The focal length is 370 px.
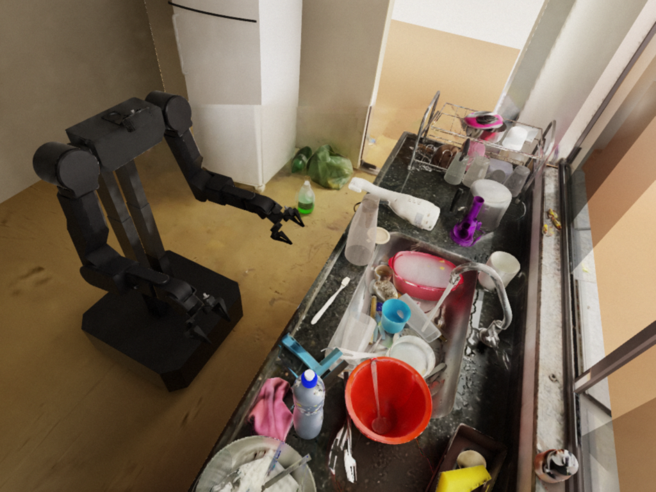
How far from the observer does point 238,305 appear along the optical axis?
206.6cm

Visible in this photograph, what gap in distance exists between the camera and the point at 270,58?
96.16 inches

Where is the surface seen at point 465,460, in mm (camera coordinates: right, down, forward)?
(280, 438, 758)

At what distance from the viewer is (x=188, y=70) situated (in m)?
2.536

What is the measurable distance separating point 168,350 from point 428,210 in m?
1.367

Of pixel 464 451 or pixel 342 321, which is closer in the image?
pixel 464 451

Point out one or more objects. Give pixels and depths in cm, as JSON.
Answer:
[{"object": "fork", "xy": [352, 460], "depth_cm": 78.6}, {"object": "blue squeegee", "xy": [326, 364], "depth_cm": 89.7}, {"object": "blue plastic cup", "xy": [391, 306], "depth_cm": 115.5}, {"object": "orange red container", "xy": [401, 391], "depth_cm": 86.9}]

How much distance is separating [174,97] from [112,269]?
0.602 m

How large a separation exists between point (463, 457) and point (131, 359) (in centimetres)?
156.3

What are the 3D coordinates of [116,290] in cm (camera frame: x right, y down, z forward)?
(-67.7, 14.2, 119.0)

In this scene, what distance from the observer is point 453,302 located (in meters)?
1.251

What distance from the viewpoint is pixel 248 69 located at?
7.888 feet

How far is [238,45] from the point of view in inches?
90.85

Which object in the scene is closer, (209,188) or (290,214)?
(290,214)

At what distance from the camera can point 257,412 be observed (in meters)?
0.818

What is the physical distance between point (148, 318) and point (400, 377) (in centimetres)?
148.5

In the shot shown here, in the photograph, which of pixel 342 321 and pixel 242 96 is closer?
pixel 342 321

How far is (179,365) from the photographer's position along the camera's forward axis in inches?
68.22
